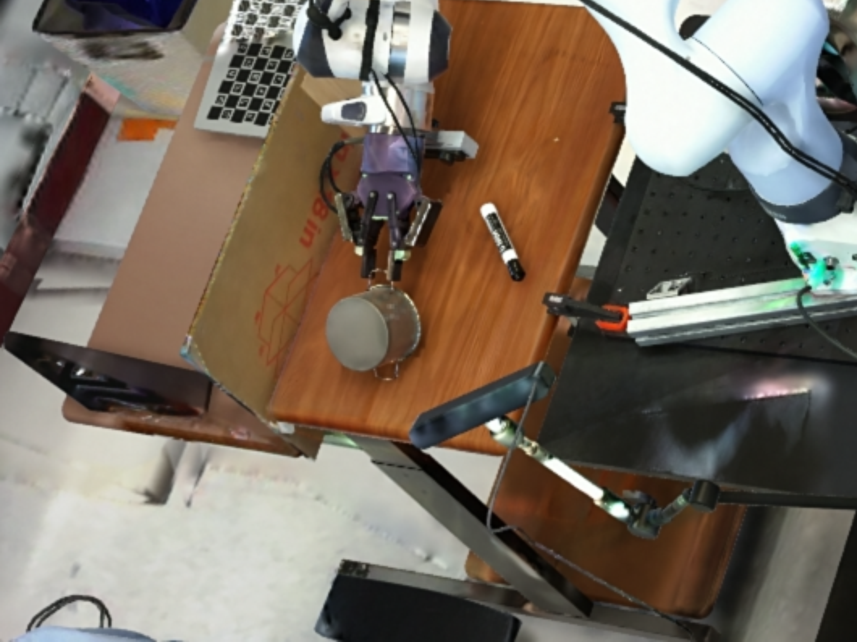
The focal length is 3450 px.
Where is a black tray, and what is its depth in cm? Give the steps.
Position in the image: (172, 403)
Edge pixels: (97, 412), (110, 352)
Apparent span = √((110 - 97)² + (412 - 352)²) = 61 px
Real span ≈ 8.4 cm
Distance from the camera = focal length × real span / apparent span = 3450 × 8.4 / 61 = 475.1 cm
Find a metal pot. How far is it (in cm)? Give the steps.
Position in the image: (384, 335)
Edge pixels: (341, 363), (412, 299)
Apparent span = √((412 - 341)² + (363 - 299)²) = 96 px
Real span ≈ 11.5 cm
Distance from the camera = focal length × real span / apparent span = 3450 × 11.5 / 96 = 413.3 cm
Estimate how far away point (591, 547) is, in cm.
476.9
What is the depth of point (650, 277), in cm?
407.5
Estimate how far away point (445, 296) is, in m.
4.191
